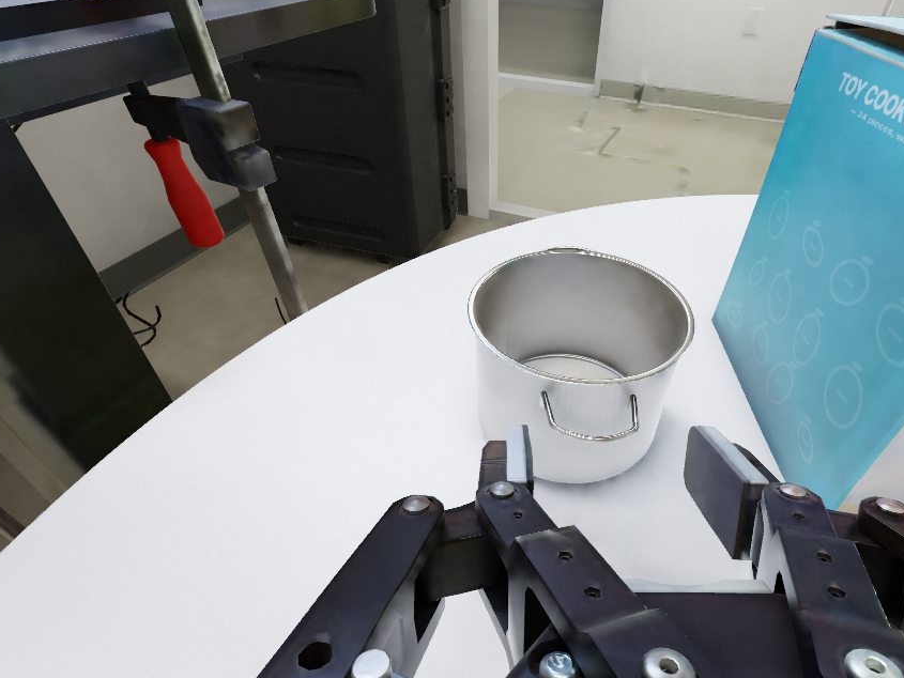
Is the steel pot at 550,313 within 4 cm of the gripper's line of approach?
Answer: yes
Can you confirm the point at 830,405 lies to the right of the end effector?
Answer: yes
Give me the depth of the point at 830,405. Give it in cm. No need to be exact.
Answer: 21 cm
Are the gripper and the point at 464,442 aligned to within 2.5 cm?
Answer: no
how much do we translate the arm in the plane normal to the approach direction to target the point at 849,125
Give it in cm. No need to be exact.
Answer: 10 cm right and 10 cm up
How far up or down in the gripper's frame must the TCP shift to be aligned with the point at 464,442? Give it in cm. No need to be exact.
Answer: 4 cm down
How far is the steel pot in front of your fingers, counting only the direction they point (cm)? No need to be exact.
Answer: 13 cm
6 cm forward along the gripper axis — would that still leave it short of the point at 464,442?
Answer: yes
